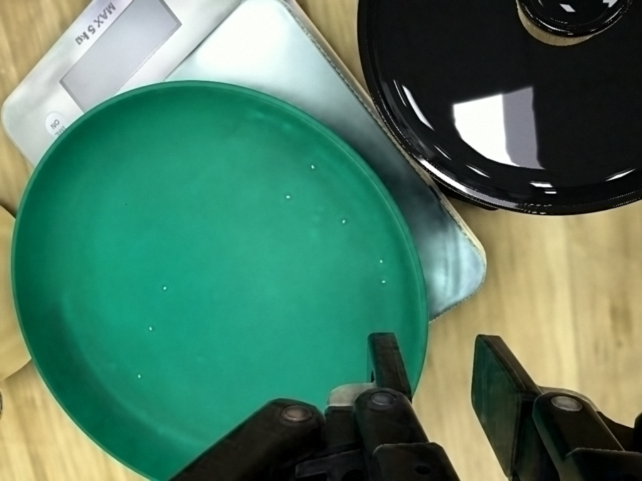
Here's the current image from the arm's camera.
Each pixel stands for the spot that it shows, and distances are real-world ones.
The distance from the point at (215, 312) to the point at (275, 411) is 16 cm.
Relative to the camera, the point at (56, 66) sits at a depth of 27 cm.
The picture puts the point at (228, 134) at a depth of 25 cm.
